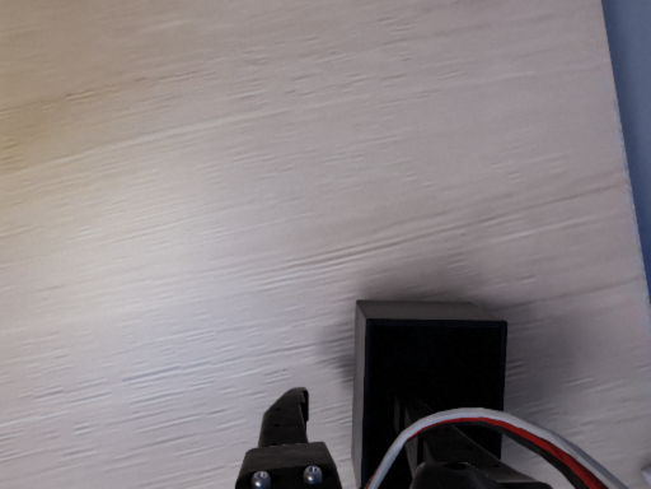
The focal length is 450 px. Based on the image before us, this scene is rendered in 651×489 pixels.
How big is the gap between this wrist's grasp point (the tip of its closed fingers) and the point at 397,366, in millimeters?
39

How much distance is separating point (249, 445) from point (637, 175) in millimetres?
264

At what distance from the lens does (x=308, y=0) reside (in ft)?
0.612

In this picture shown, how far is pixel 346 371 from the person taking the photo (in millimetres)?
197

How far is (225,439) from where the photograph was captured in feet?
0.649

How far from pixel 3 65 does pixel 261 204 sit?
11.8cm

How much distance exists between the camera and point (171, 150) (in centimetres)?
18.9

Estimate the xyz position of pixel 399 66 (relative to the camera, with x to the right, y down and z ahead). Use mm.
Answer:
(31, -74, 189)

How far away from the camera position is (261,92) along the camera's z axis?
18.8 centimetres

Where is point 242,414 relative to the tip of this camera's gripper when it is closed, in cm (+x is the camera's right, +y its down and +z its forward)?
(-4.2, 1.9, 3.1)

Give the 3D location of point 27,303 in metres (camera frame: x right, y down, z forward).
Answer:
(-0.125, 0.025, 0.191)

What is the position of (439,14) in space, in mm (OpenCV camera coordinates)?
(47, -95, 189)

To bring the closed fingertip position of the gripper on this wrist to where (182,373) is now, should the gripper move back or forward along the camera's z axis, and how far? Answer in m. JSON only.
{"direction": "forward", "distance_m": 0.029}

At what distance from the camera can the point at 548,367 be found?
0.200 m

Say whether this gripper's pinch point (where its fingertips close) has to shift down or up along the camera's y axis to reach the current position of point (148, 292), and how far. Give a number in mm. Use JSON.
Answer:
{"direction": "up", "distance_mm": 34}

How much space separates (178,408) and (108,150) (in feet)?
0.369

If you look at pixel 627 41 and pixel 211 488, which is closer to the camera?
pixel 211 488

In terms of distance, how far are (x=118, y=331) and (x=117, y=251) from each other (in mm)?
34

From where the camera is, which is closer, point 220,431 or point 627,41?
point 220,431

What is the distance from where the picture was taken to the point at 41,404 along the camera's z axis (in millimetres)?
194

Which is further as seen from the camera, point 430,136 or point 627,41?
point 627,41

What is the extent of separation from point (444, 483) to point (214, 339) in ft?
0.427

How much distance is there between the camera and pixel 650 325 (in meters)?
0.200

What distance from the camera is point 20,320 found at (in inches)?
7.54

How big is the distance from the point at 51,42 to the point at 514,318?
0.738 ft
